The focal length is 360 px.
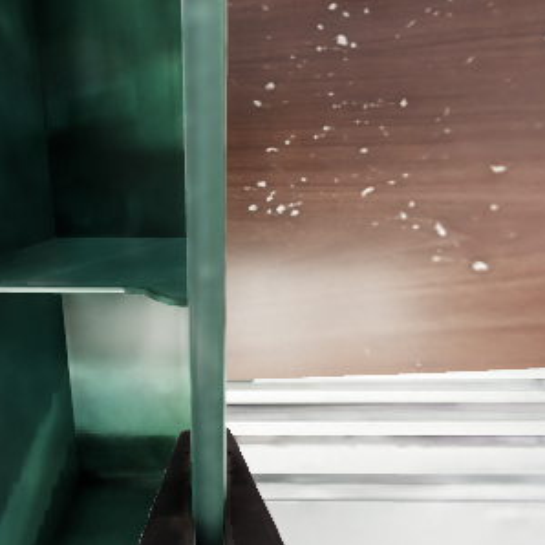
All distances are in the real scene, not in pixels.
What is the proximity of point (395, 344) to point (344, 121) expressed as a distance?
0.132 m

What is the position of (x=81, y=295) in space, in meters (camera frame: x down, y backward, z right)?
(0.008, -0.127, -0.079)

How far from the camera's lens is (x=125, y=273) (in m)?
0.075

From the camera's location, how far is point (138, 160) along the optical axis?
11.9 cm

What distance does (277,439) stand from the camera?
0.811ft

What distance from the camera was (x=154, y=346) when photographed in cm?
13.7

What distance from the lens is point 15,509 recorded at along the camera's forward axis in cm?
9.7

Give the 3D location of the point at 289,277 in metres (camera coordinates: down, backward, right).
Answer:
(0.001, -0.210, 0.001)

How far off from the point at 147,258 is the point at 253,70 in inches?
5.21

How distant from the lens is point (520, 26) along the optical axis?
19.9 centimetres

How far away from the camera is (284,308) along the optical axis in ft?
0.703

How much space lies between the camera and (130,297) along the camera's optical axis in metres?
0.130

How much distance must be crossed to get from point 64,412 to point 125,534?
5.1 centimetres

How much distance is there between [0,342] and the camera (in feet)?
0.288

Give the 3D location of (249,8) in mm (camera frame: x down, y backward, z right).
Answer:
(-129, -169, -17)
